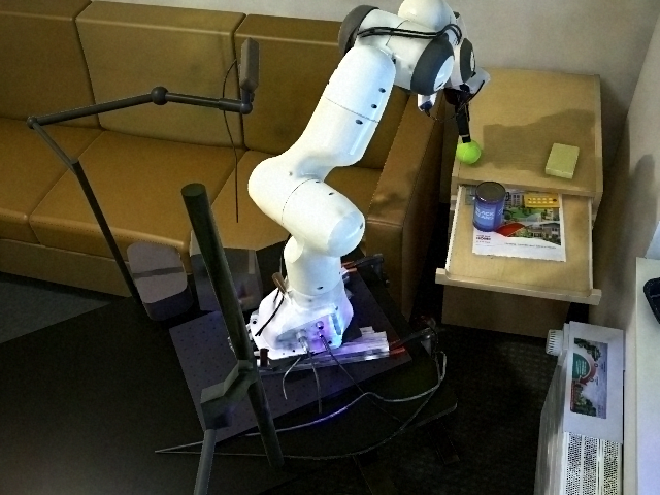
Compared with the yellow card at x=530, y=198, is the grey rounded block at x=152, y=275 farther from the camera? Write 1 for yes and 0 for no. 0
In this picture, how far from the camera is the printed magazine at x=538, y=238? 1.75 m.
The point at x=89, y=258 vs the pale yellow block at x=566, y=155: is the first one farther from the camera? Write 1 for yes and 0 for no. 1
